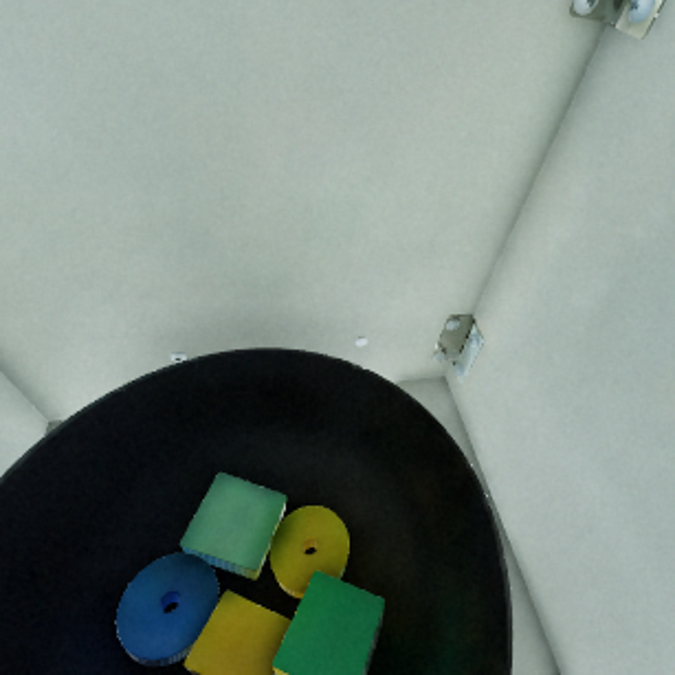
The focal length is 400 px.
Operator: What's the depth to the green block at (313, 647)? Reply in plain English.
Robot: Somewhere near 144 millimeters.
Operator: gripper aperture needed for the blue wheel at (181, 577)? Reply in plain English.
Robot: Probably around 34 millimeters.
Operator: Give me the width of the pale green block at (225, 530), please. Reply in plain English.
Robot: roughly 34 millimeters
